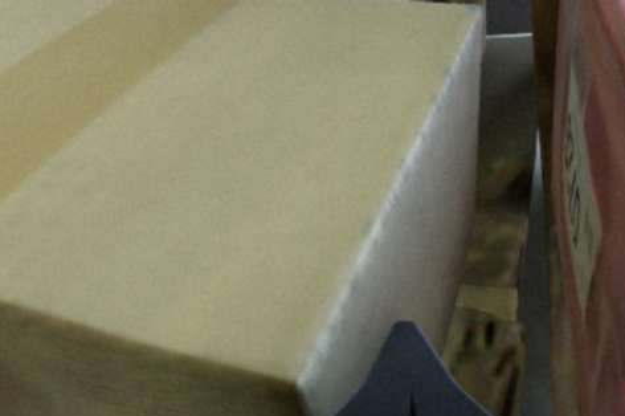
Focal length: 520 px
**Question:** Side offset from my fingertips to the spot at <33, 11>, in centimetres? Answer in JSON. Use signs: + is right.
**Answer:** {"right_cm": -13.4}

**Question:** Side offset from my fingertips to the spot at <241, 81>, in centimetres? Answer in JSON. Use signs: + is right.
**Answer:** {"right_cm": -4.3}

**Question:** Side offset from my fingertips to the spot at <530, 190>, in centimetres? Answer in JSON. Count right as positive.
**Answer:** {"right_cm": 7.2}

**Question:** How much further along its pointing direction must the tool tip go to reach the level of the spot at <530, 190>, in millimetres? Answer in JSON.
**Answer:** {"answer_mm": 167}

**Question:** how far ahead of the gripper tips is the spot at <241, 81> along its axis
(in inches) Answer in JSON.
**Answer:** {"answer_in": 1.9}

